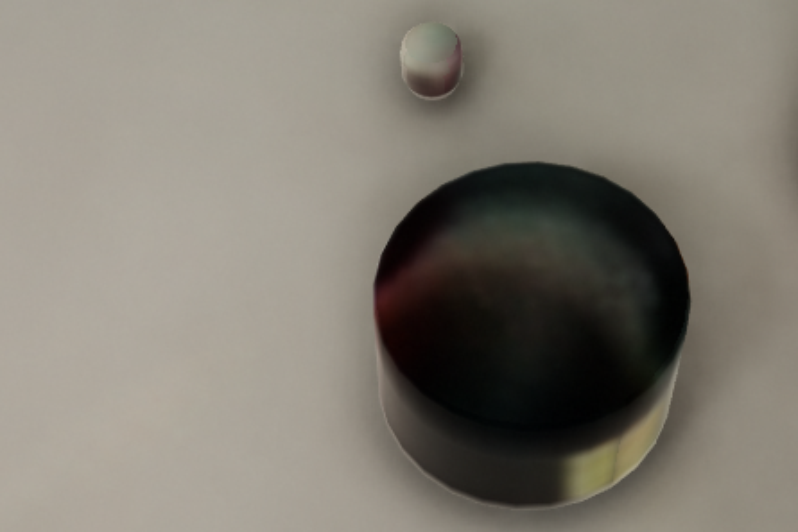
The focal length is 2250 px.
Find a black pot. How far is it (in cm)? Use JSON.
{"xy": [560, 264], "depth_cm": 35.8}
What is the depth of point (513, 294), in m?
0.357
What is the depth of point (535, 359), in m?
0.351
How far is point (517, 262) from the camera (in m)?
0.359
